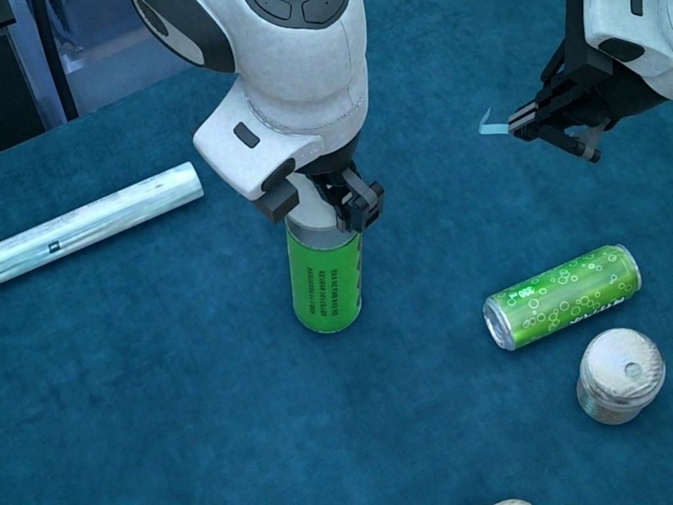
Operator: Looking at this photo, what's the depth of the spot at pixel (x=296, y=2)?
Robot: Roughly 0.87 m.
Operator: how far away is the spot at pixel (x=146, y=189) from the camera in this shot
Robot: 1.40 m.
Operator: Is the spot at pixel (x=16, y=265) at a shallower depth than the spot at pixel (x=111, y=6)? Answer yes or no.
Robot: Yes
Operator: Which one is closer to the lens, the green drink can at (x=598, y=289) or the spot at pixel (x=656, y=5), in this image?
Robot: The spot at pixel (x=656, y=5) is in front.
